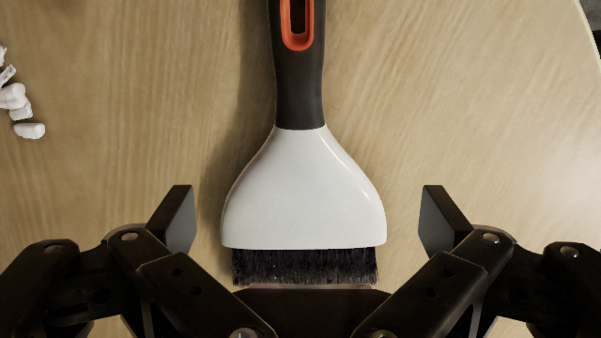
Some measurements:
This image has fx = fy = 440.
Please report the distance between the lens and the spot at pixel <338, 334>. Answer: approximately 89 millimeters
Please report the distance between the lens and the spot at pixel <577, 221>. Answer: approximately 395 millimeters
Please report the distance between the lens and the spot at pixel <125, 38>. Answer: approximately 306 millimeters
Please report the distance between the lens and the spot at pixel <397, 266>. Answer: approximately 430 millimeters
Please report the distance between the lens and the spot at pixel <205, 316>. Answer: approximately 85 millimeters
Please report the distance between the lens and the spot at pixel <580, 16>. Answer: approximately 293 millimeters
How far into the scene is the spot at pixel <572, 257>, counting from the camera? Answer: approximately 112 millimeters
